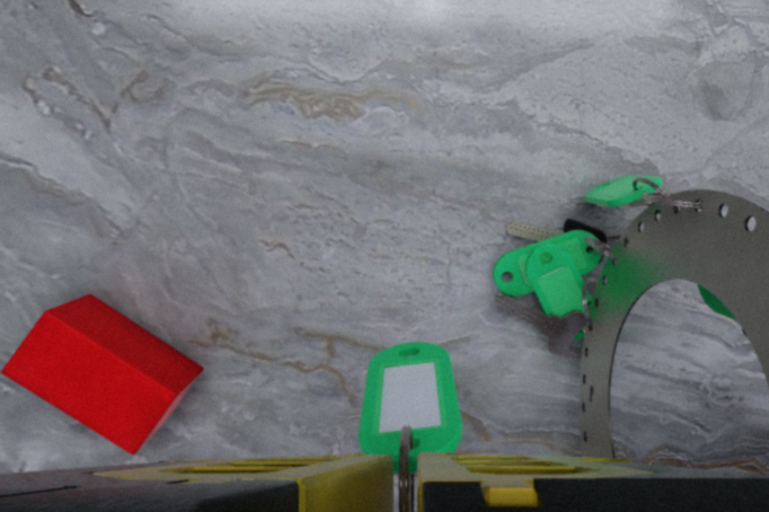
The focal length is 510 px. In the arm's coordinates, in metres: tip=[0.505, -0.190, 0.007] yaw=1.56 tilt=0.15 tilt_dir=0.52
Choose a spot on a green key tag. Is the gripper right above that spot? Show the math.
Green key tag: pixel (408, 407)
Going straight down, the gripper lands at: (405, 470)
Offset right in the image ~ 0.002 m
Offset up in the image ~ 0.003 m
Image right, in the arm's axes = (cos(yaw), sin(yaw)) = (cos(1.56), sin(1.56)) = (0.011, 1.000)
Image up, in the arm's axes = (-sin(yaw), cos(yaw)) = (-1.000, 0.011)
Move = offset right * image right + offset up * image up = 0.002 * (0.011, 1.000) + 0.003 * (-1.000, 0.011) = (-0.003, 0.002) m
Target = tip + move = (0.505, -0.190) + (-0.003, 0.002) = (0.502, -0.188) m
Distance to move = sqrt((-0.003)**2 + 0.002**2) = 0.004 m
Lined up (within 0.02 m)? 0.004 < 0.02, so yes
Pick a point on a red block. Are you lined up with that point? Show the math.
Red block: pixel (126, 386)
Going straight down, the gripper lands at: (405, 470)
Offset right in the image ~ -0.106 m
Offset up in the image ~ -0.026 m, after correcting for the viewing angle (in raw pixels, the point is above the landing spot)
Image right, in the arm's axes = (cos(yaw), sin(yaw)) = (cos(1.56), sin(1.56)) = (0.011, 1.000)
Image up, in the arm's axes = (-sin(yaw), cos(yaw)) = (-1.000, 0.011)
Move = offset right * image right + offset up * image up = -0.106 * (0.011, 1.000) + (-0.026) * (-1.000, 0.011) = (0.025, -0.106) m
Target = tip + move = (0.505, -0.190) + (0.025, -0.106) = (0.530, -0.296) m
Distance to move = sqrt(0.025**2 + (-0.106)**2) = 0.109 m
Lined up (within 0.02 m)? 0.109 >= 0.02, so no
